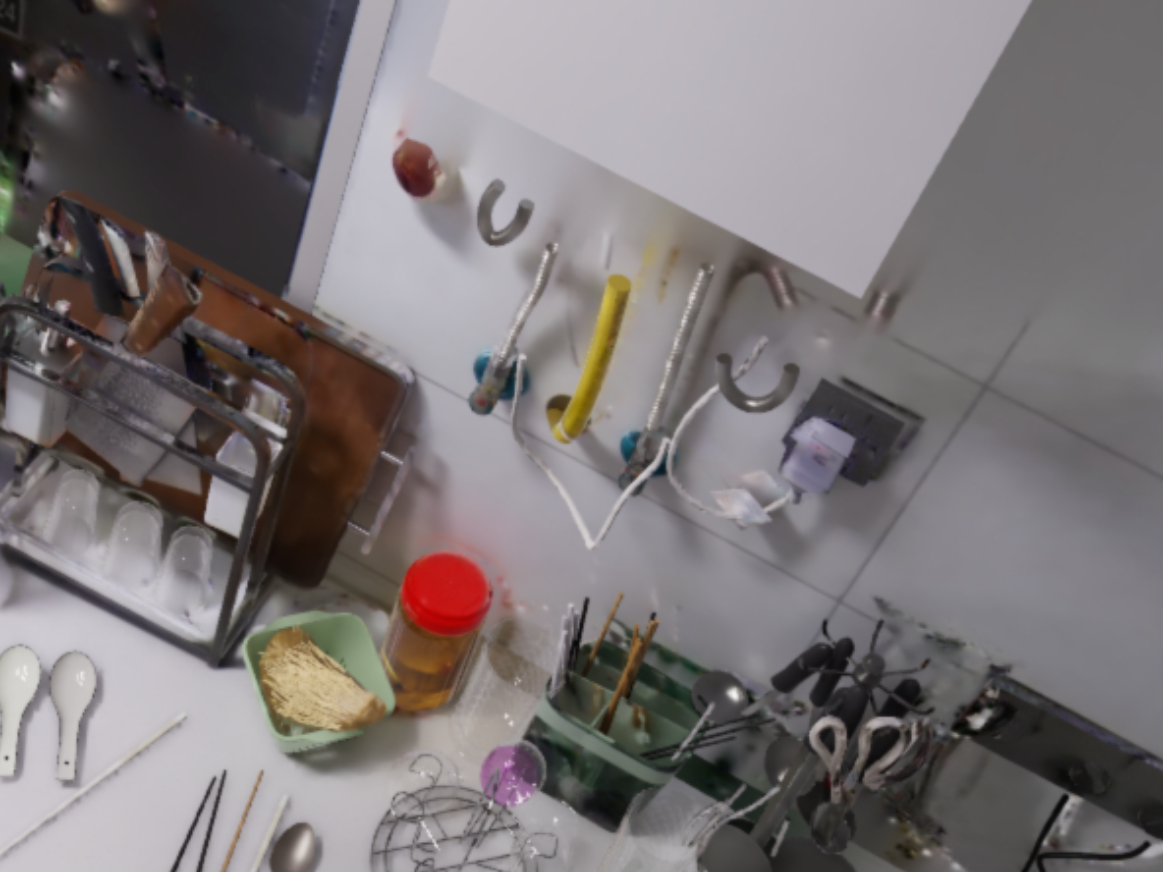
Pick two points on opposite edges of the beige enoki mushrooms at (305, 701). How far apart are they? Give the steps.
Physical size ~ 8.2 cm
Edges: (281, 730), (339, 664)
Apparent size = sqrt((339 - 281)**2 + (730 - 664)**2) = 88 px
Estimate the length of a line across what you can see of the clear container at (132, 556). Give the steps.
Physical size ~ 8.5 cm
Edges: (124, 586), (148, 503)
Apparent size = sqrt((148 - 124)**2 + (586 - 503)**2) = 86 px
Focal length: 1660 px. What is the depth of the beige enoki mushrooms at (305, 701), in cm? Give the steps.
Depth = focal length * physical size / apparent size = 1660 * 8.2 / 88 = 154.7 cm
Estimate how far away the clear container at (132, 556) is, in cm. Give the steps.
Depth = focal length * physical size / apparent size = 1660 * 8.5 / 86 = 164.1 cm
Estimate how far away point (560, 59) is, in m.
1.094
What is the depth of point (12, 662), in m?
1.565
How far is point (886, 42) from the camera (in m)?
0.994
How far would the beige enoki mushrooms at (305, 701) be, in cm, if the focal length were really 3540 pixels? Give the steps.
Depth = focal length * physical size / apparent size = 3540 * 8.2 / 88 = 329.9 cm
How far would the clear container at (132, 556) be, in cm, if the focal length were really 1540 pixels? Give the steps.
Depth = focal length * physical size / apparent size = 1540 * 8.5 / 86 = 152.2 cm
